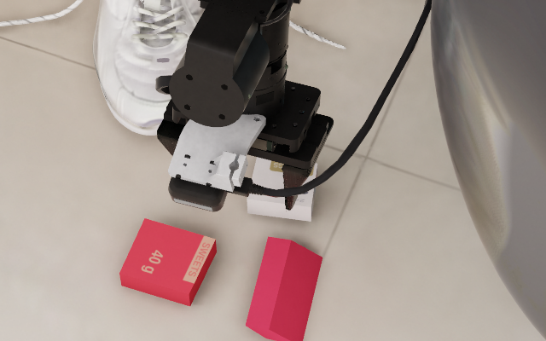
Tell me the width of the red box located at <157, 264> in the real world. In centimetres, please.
6 cm
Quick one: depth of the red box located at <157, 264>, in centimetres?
157 cm
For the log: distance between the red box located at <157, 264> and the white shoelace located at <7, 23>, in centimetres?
29 cm
